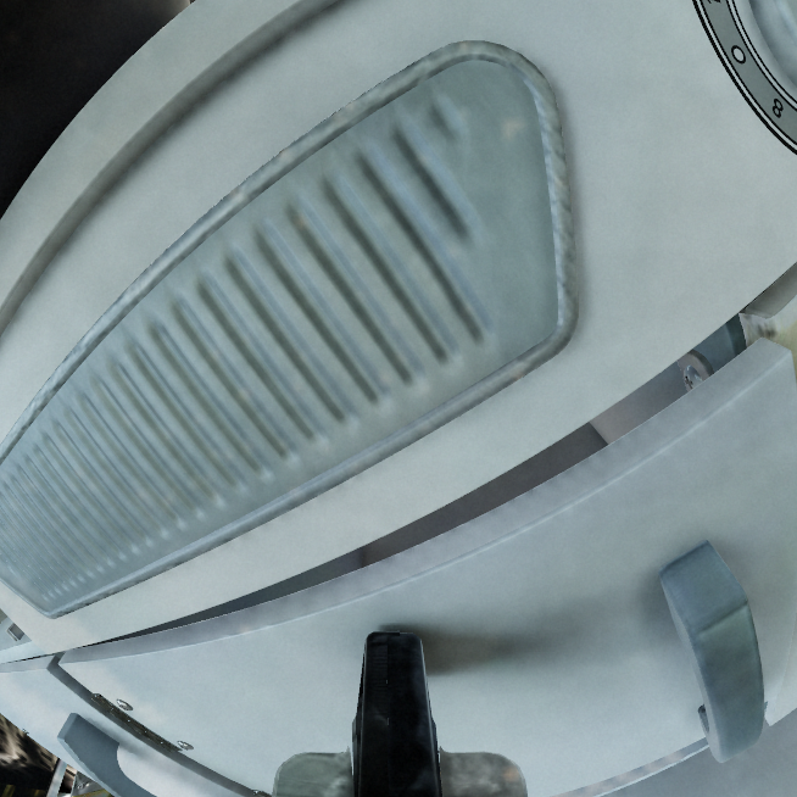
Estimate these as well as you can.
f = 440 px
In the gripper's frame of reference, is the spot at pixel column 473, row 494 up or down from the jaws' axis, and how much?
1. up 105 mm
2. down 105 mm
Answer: 2
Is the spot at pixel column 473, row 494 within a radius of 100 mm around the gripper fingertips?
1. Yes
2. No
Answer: 2
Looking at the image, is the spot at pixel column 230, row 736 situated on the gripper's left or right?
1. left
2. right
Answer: 1
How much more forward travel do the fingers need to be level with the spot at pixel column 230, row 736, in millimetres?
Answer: 17 mm
